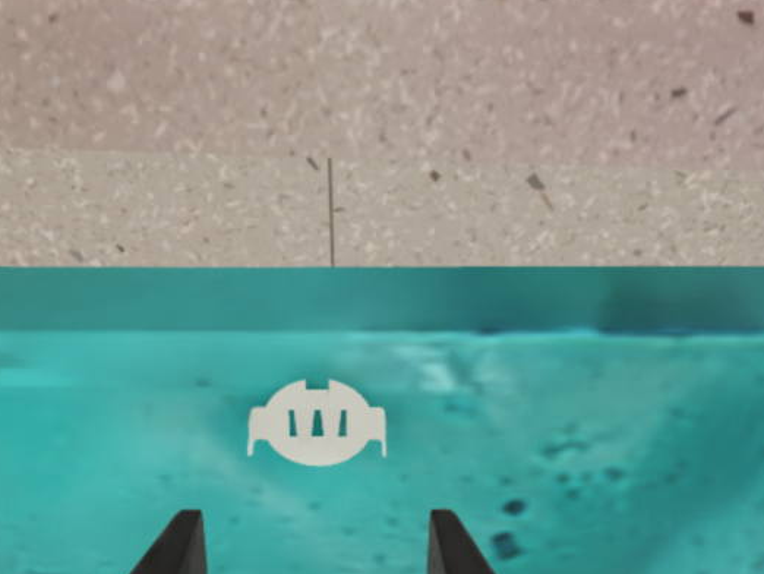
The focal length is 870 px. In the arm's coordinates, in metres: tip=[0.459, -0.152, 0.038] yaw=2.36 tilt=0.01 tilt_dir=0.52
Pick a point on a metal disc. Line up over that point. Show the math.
Metal disc: pixel (286, 400)
Spot straight below the gripper: (320, 428)
Offset right in the image ≈ -0.006 m
Offset up in the image ≈ 0.007 m
Image right, in the arm's axes = (cos(yaw), sin(yaw)) = (cos(2.36), sin(2.36)) = (-0.710, 0.704)
Image up, in the arm's axes = (-sin(yaw), cos(yaw)) = (-0.704, -0.710)
Move = offset right · image right + offset up · image up = -0.006 · (-0.710, 0.704) + 0.007 · (-0.704, -0.710) = (-0.001, -0.009) m
New position = tip + move = (0.459, -0.152) + (-0.001, -0.009) = (0.458, -0.161) m
Distance to move = √((-0.001)² + (-0.009)²) = 0.009 m
Lined up before the move (within 0.02 m)? 0.009 < 0.02, so yes
